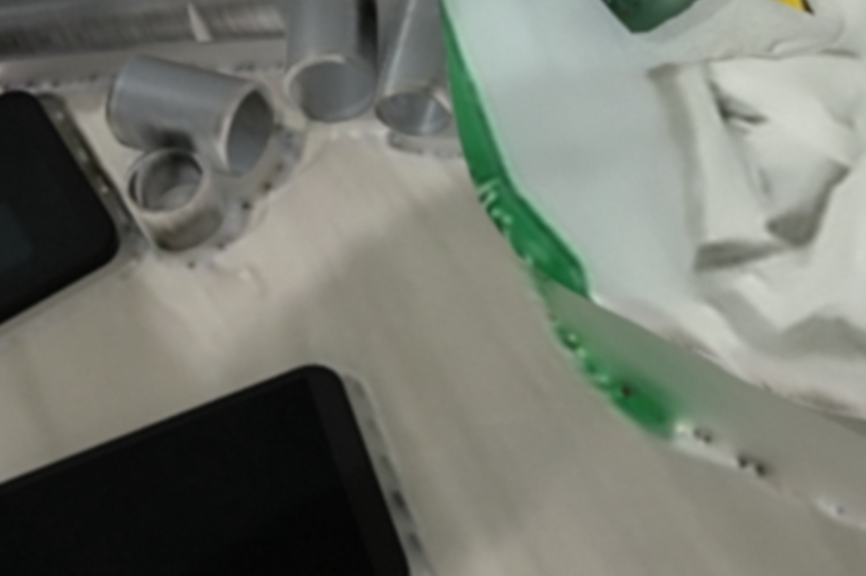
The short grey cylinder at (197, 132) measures 0.046 m across.
